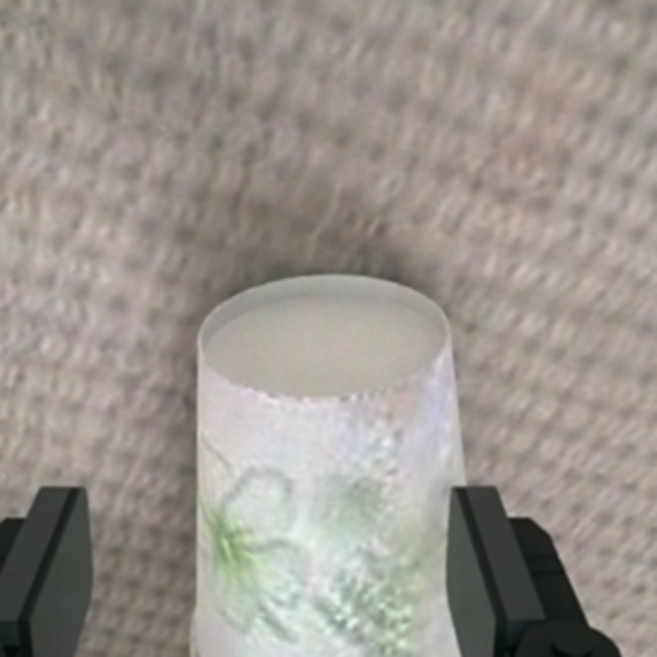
Estimate how far from the lens pixel <625, 146> is. (in centimeters) Roughly is fine. Answer: 23 cm.
Camera-wise, the white cups at pixel <306, 522> or pixel <183, 589>, which is closer? Answer: The white cups at pixel <306, 522>.
Guess how far pixel <427, 337> is from the lens. (in centimeters) Roughly is fine. Answer: 22 cm.
Need depth of pixel <644, 425> from the camera. (in centimeters) Roughly is fine. Answer: 27 cm.
Please tell me the depth of pixel <340, 363> as seen from the camera. (in centimeters) Roughly is fine. Answer: 22 cm.
Give me the depth of pixel <381, 216>. (in centimeters) Roughly is fine. Answer: 23 cm.
please estimate depth for pixel <610, 314>
(in centimeters) Roughly is fine. Answer: 25 cm.
I want to know how far the white cups at pixel <306, 522> is from pixel <625, 146>. (in centimeters) Roughly is fine. Answer: 10 cm.
